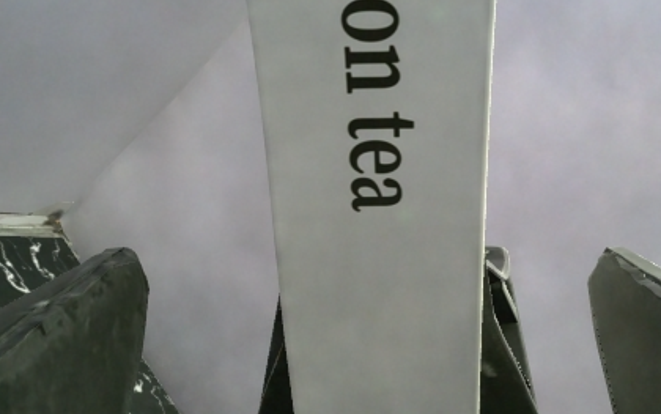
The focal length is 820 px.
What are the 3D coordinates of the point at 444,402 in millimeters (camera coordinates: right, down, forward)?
(26, 44, 180)

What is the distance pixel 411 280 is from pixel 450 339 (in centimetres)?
1.7

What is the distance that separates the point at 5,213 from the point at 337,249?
966 mm

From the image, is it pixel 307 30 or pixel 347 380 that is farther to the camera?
pixel 347 380

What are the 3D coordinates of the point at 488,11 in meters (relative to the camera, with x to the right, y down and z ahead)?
(0.026, -0.032, 0.136)

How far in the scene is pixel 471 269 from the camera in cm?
16.2

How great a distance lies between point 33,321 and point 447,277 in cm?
8.3

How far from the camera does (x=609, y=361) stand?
0.460ft

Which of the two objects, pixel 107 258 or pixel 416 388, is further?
pixel 416 388

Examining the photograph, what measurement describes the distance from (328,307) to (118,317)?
0.046 meters

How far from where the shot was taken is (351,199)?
6.13 inches

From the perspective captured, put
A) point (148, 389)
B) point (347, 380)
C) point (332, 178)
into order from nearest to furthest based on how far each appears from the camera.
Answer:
point (332, 178), point (347, 380), point (148, 389)

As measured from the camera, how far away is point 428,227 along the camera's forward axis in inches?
6.21

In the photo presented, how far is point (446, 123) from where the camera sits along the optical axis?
147mm

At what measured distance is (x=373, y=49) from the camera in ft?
0.461

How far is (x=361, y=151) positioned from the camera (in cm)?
15.1

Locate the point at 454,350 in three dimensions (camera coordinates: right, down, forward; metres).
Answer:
(0.026, 0.031, 0.173)

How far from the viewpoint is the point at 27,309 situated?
4.49 inches

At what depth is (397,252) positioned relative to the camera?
16.1 centimetres

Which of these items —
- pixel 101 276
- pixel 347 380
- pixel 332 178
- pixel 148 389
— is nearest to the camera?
pixel 101 276

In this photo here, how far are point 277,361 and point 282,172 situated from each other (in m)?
0.108

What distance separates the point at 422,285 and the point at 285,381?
98mm

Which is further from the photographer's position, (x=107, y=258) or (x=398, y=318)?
(x=398, y=318)
